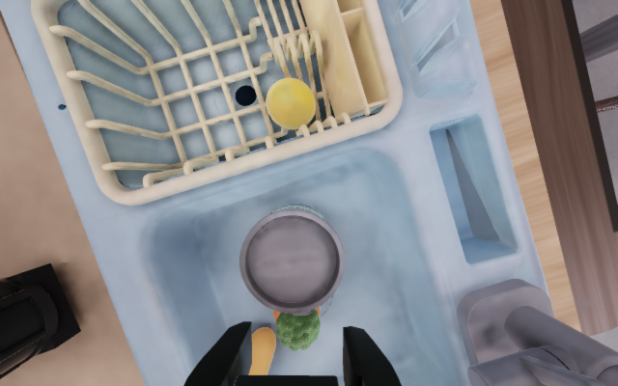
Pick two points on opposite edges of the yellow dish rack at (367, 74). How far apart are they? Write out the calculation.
Real size ≈ 18.9 cm
Edges: (65, 102), (401, 102)
Size in pixels = 401 - 65 = 336 px
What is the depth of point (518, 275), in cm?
14.6
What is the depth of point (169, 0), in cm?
14.9
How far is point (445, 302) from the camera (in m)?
0.148
